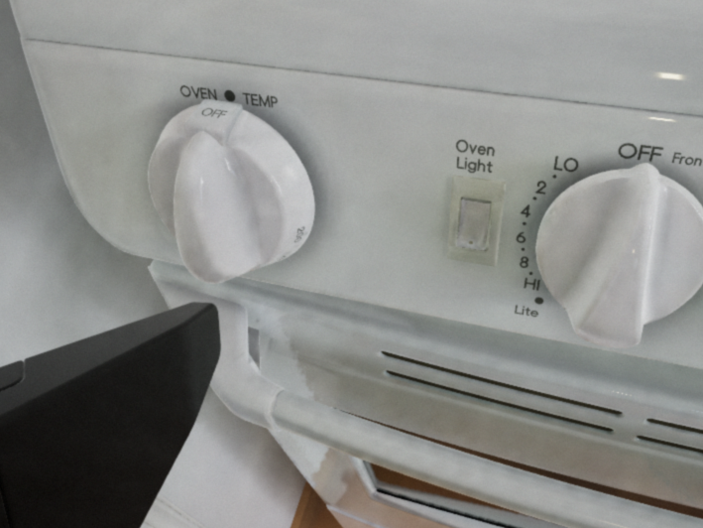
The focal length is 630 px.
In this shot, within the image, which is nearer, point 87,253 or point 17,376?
point 17,376

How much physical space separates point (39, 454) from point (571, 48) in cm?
15.8

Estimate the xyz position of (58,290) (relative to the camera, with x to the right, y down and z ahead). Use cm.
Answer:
(-18.2, 1.6, 41.3)

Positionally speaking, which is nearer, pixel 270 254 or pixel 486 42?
pixel 486 42

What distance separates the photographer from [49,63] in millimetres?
234

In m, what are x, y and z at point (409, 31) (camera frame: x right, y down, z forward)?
(0.017, -0.068, 0.183)

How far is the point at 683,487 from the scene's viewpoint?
30.0 cm

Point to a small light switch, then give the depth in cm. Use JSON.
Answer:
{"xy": [473, 218], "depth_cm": 20.4}

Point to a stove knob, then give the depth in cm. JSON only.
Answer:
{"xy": [637, 239], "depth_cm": 15.9}

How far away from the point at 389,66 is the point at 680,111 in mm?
85

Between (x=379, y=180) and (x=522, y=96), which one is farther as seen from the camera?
(x=379, y=180)

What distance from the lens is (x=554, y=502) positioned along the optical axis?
237mm

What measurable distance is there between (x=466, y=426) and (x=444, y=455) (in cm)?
7.7

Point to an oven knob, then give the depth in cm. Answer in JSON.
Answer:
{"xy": [223, 162], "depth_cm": 20.1}

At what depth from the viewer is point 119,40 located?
0.219m

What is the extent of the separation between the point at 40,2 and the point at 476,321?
185 millimetres

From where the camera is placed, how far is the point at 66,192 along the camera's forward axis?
1.326ft

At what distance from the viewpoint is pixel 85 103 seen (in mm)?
238

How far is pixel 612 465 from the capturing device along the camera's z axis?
30.6 cm

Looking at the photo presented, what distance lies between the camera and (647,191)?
0.521 ft
